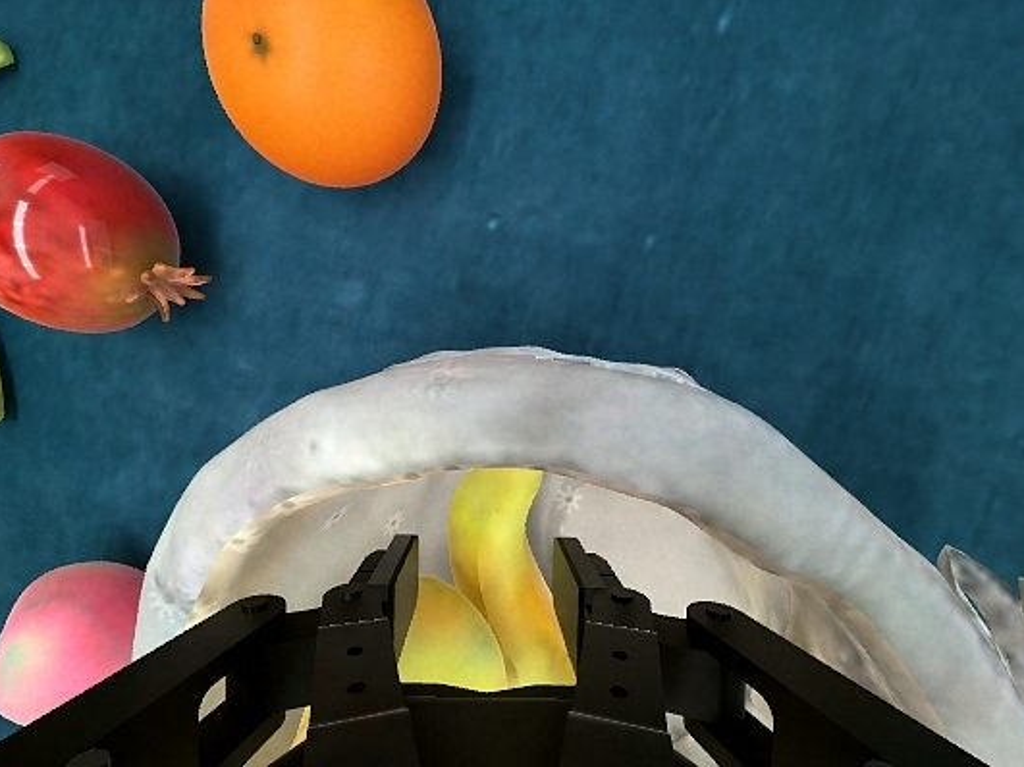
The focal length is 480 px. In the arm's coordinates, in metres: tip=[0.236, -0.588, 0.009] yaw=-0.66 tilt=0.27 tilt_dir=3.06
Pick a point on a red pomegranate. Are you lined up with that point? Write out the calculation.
Red pomegranate: pixel (76, 216)
Where the gripper would land: (505, 524)
Gap right in the image ~ -0.157 m
Gap up in the image ~ 0.108 m
Image right, in the arm's axes = (cos(yaw), sin(yaw)) = (cos(-0.66), sin(-0.66)) = (0.790, -0.613)
Image up, in the arm's axes = (-sin(yaw), cos(yaw)) = (0.613, 0.790)
Move = gap right * image right + gap up * image up = -0.157 * (0.790, -0.613) + 0.108 * (0.613, 0.790) = (-0.058, 0.182) m
New position = tip + move = (0.236, -0.588) + (-0.058, 0.182) = (0.178, -0.406) m
Distance to move = sqrt((-0.058)**2 + 0.182**2) = 0.191 m
Lined up (within 0.02 m)? 0.191 >= 0.02, so no
